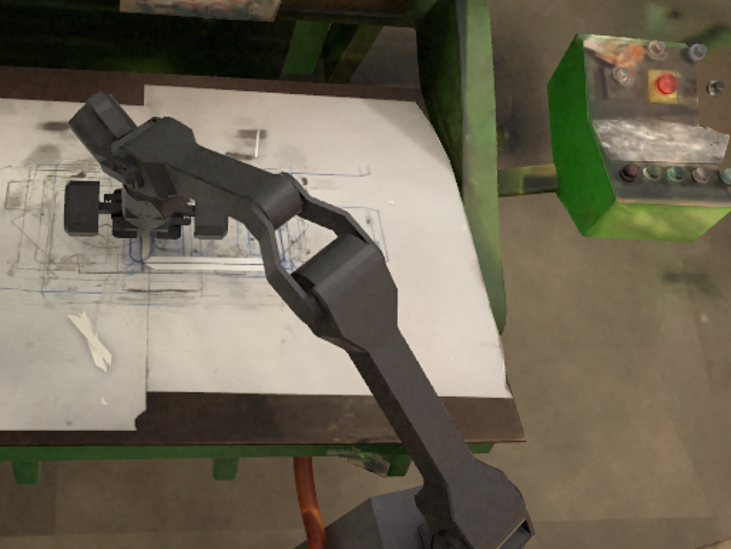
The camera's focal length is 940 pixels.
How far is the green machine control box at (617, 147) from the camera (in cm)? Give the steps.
True span ≈ 29.6 cm
Edge pixels: (609, 238), (627, 38)
Apparent span = √((627 − 609)² + (238 − 38)²) = 201 px
Distance = focal length × true span ÷ apparent span = 940 × 29.6 ÷ 201 = 138.4 cm
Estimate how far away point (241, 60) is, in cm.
183.7
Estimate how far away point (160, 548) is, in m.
1.764
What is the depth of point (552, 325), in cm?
207.6
